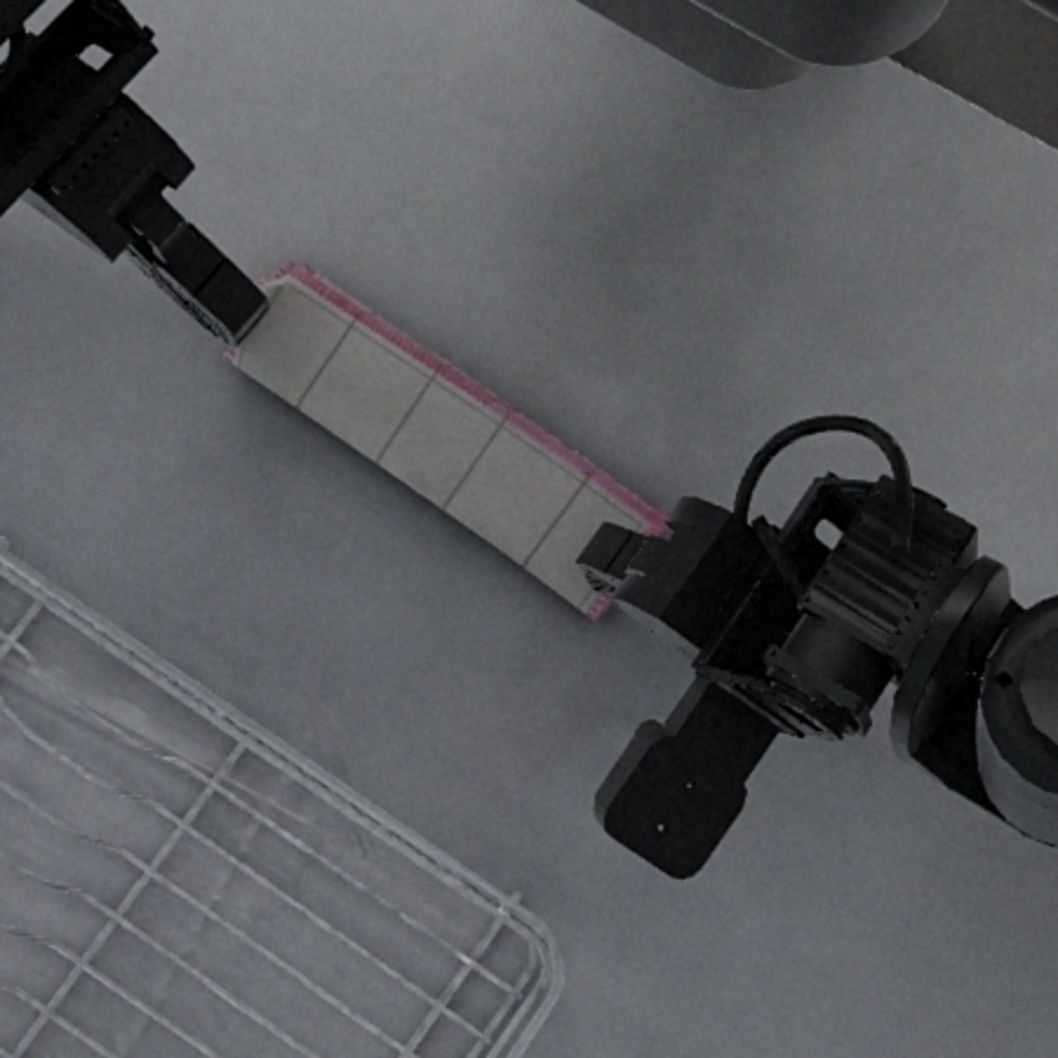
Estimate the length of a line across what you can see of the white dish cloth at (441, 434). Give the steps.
Actual size ≈ 6.3 cm
Edge pixels: (407, 483), (478, 383)
Size in the image = √((478 − 407)² + (483 − 383)²) = 123 px
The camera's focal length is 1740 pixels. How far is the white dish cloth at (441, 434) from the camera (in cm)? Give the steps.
Distance = focal length × actual size ÷ size in the image = 1740 × 6.3 ÷ 123 = 89.1 cm
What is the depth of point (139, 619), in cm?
89.3
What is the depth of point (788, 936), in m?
0.901
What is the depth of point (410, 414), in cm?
89.1
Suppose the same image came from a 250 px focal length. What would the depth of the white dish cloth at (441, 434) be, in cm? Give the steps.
Distance = focal length × actual size ÷ size in the image = 250 × 6.3 ÷ 123 = 12.8 cm
